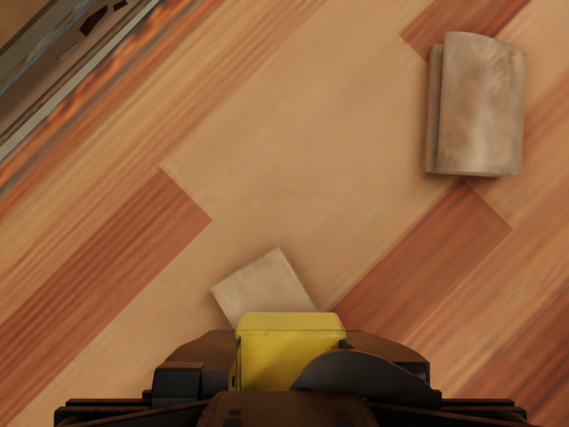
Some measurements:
depth at the surface at x=108, y=408 (millimeters) = 121
true distance the surface at x=369, y=313 to the surface at x=61, y=268 (millimeters) = 126
true distance the surface at x=409, y=333 to the surface at x=108, y=408 (millimeters) = 148
depth of the surface at x=409, y=333 (millimeters) = 241
the surface at x=61, y=268 depth estimate (millimeters) = 242
the surface at x=369, y=313 observed depth (millimeters) = 241
the surface at x=324, y=203 depth from viewpoint (millimeters) = 243
the surface at x=390, y=339 distance from lens (millimeters) = 241
